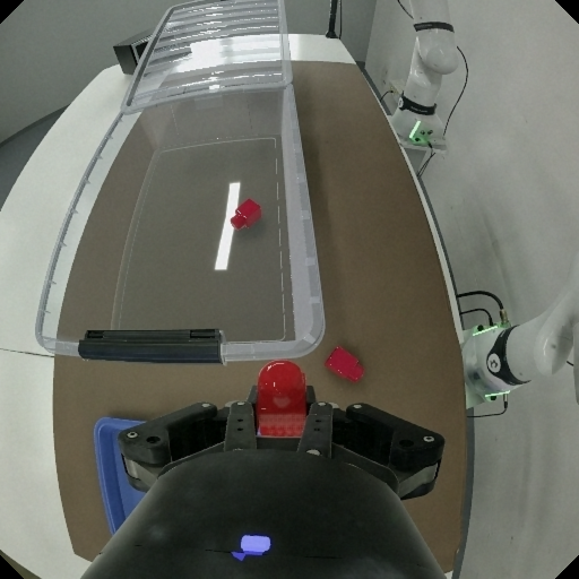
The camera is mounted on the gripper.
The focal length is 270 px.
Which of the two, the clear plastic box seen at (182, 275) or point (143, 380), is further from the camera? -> The clear plastic box seen at (182, 275).
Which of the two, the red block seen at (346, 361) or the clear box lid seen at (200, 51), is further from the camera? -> The clear box lid.
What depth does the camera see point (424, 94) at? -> Roughly 610 millimetres.
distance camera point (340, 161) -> I'd say 578 millimetres.
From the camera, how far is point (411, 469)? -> 80 millimetres or so.
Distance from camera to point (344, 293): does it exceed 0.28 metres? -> Yes
